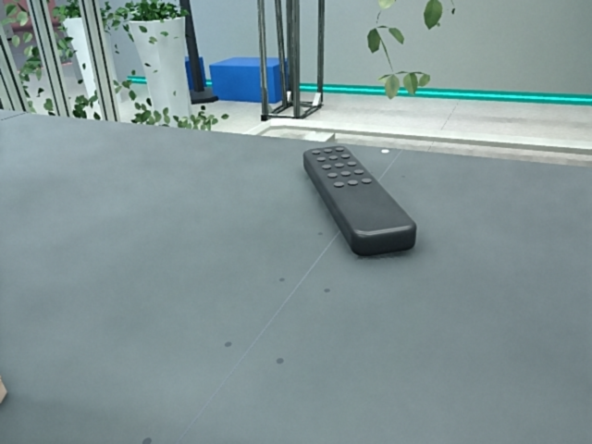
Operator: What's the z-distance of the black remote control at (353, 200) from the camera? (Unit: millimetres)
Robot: 265 millimeters.
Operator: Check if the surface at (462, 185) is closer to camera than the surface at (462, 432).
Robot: No.
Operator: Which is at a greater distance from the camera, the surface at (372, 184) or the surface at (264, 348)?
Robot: The surface at (372, 184).
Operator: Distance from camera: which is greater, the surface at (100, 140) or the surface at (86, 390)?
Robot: The surface at (100, 140).
